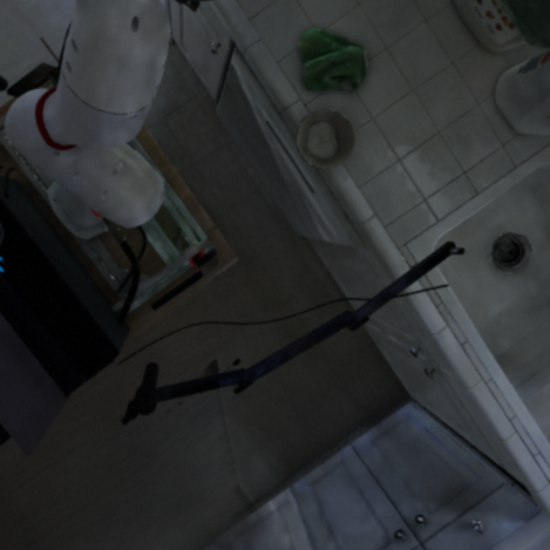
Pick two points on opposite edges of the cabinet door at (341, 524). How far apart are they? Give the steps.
Physical span ≈ 29.7 cm
Edge pixels: (313, 545), (385, 495)
Span in pixels = √((385 − 313)² + (545 − 495)²) = 88 px
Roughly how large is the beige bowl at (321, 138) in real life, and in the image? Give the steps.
Physical span ≈ 12.1 cm
Edge pixels: (304, 159), (345, 118)
Span in pixels = √((345 − 304)² + (159 − 118)²) = 58 px
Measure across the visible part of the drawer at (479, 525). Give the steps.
Physical span ≈ 12.3 cm
Edge pixels: (469, 511), (494, 546)
Span in pixels = √((494 − 469)² + (546 − 511)²) = 43 px
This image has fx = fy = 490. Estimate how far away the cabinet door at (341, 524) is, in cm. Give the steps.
Distance from the camera = focal length × physical span / span in pixels = 490 × 29.7 / 88 = 165.4 cm
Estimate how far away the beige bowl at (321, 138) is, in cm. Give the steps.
Distance from the camera = focal length × physical span / span in pixels = 490 × 12.1 / 58 = 102.2 cm
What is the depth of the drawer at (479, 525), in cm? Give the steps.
Distance from the camera = focal length × physical span / span in pixels = 490 × 12.3 / 43 = 140.2 cm
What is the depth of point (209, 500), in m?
2.09
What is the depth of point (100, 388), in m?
2.03
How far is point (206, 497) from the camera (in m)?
2.09
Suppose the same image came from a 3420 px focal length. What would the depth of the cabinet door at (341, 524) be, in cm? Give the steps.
Distance from the camera = focal length × physical span / span in pixels = 3420 × 29.7 / 88 = 1154.2 cm
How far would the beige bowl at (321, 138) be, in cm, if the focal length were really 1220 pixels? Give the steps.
Distance from the camera = focal length × physical span / span in pixels = 1220 × 12.1 / 58 = 254.5 cm
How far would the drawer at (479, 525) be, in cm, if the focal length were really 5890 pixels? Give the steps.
Distance from the camera = focal length × physical span / span in pixels = 5890 × 12.3 / 43 = 1684.8 cm
